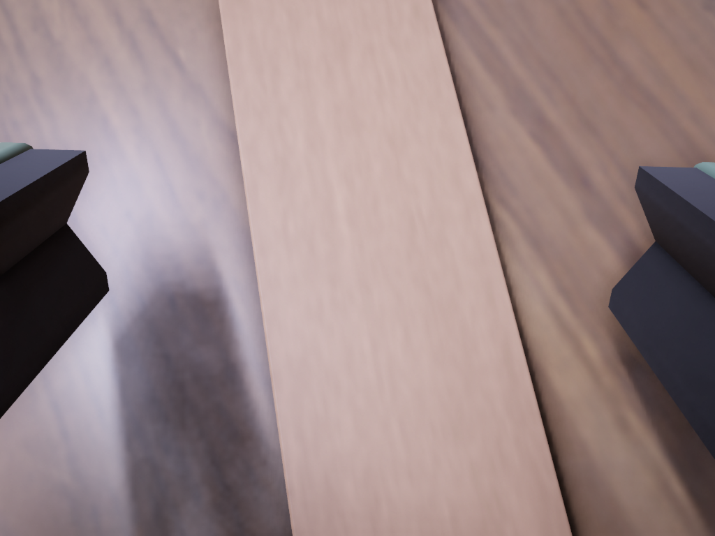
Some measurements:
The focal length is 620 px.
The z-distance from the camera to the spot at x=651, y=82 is 12.0 cm.
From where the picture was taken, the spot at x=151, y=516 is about 9.9 cm away.
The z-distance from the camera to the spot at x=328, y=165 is 10.4 cm.
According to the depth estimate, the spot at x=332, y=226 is 10.1 cm from the camera.
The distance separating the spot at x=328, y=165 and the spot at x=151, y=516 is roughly 6.4 cm.
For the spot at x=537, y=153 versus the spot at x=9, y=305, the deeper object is the spot at x=537, y=153.
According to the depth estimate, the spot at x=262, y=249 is 10.0 cm from the camera.
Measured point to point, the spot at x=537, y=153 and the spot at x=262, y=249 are 5.5 cm apart.
